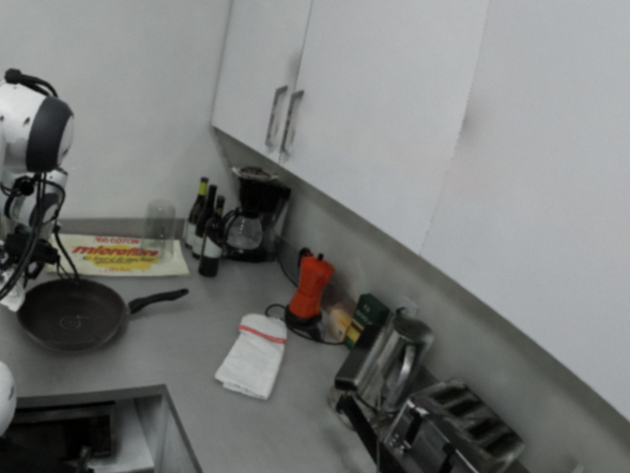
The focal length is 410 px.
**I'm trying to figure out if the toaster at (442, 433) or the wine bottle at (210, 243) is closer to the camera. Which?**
The toaster

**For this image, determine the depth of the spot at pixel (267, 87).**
About 1164 millimeters

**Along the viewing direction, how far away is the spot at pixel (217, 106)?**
About 1461 millimeters

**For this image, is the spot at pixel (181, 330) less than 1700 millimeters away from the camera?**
Yes

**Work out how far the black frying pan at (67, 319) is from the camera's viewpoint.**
About 990 millimeters

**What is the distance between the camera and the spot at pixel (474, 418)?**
About 844 millimeters

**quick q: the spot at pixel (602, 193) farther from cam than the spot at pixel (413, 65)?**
No

